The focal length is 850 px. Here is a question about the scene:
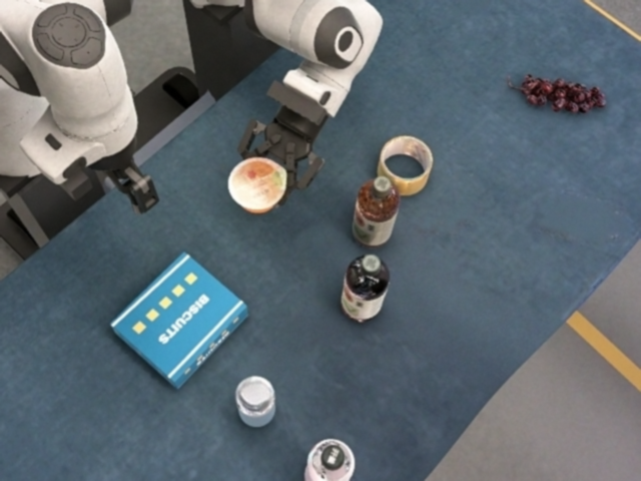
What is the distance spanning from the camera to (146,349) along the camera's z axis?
1.302 m

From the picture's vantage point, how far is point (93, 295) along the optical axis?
138.6cm

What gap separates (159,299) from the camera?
1.334 metres

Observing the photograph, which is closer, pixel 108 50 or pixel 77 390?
pixel 108 50

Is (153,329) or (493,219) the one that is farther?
(493,219)

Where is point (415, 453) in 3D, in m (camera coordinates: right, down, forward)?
(0.145, 0.327, 1.306)

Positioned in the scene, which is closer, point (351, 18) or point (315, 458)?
point (315, 458)

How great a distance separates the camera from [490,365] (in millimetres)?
1364

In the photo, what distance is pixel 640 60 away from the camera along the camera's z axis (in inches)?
63.18

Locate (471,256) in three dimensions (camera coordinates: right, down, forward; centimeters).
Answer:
(25.5, 2.6, 143.7)

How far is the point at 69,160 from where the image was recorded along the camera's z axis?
93.1cm

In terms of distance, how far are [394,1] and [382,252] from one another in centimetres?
52.2

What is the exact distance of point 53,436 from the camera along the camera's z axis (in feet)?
4.252

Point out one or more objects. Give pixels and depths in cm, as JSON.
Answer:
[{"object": "yellow tape roll", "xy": [423, 154], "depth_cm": 147.4}, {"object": "orange cup", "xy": [259, 185], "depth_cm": 133.2}, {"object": "blue box", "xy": [182, 339], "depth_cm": 131.0}, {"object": "reddish brown bottle", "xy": [373, 223], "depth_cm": 133.8}, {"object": "dark brown bottle", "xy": [355, 298], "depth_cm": 128.6}]

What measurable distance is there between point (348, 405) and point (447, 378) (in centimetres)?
16.5

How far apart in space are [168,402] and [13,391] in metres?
0.241

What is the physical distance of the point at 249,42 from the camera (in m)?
1.710

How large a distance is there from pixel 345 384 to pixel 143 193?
49.0cm
